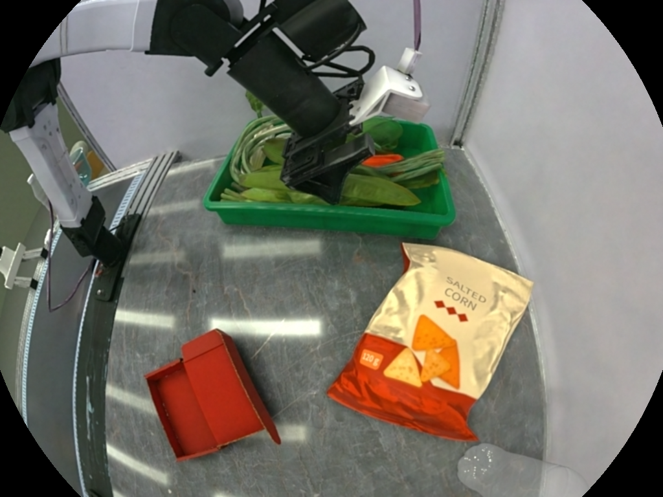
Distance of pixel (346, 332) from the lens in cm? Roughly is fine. ~29 cm
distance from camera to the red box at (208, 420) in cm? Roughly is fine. ~21 cm
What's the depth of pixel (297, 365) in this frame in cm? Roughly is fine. ~27 cm
